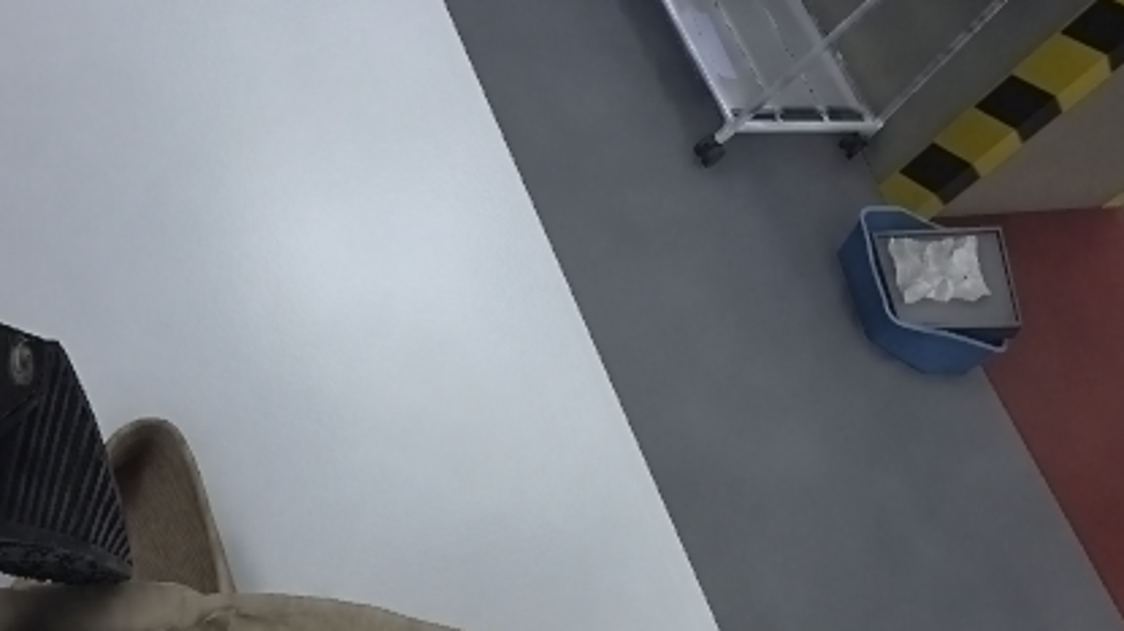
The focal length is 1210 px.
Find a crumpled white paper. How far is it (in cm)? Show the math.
Pixel: (938, 283)
Endpoints: (896, 271), (977, 267)
Size in pixels = sqrt((977 - 896)^2 + (271 - 267)^2) = 81 px
True size: about 13.9 cm
Distance from the camera = focal length * true size / size in pixels = 1210 * 13.9 / 81 = 207.6 cm
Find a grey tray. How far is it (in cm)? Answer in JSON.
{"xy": [981, 329], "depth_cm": 202.1}
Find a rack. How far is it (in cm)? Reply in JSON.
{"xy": [738, 77], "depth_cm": 207.5}
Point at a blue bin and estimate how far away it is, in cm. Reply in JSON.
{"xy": [878, 326], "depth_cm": 198.6}
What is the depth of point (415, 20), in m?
0.64
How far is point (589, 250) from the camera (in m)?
1.80
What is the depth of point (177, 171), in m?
0.52
